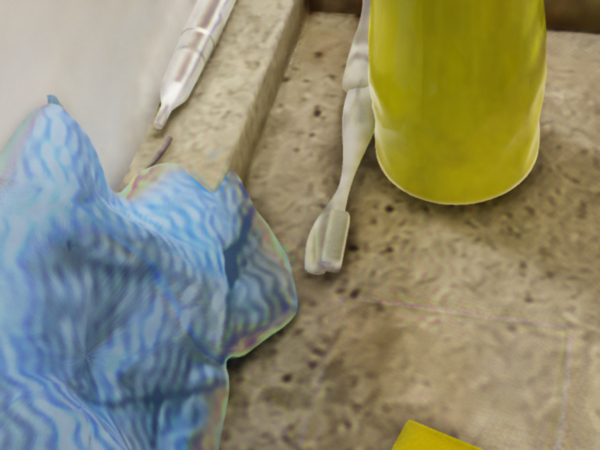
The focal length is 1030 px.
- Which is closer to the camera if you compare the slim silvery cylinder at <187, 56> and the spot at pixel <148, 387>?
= spot at pixel <148, 387>
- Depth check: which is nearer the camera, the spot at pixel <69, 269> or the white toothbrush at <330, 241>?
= spot at pixel <69, 269>
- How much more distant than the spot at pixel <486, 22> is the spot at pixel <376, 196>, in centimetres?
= 8.1
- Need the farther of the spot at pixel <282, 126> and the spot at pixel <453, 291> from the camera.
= spot at pixel <282, 126>
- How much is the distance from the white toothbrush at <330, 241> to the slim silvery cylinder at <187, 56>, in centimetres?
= 10.4
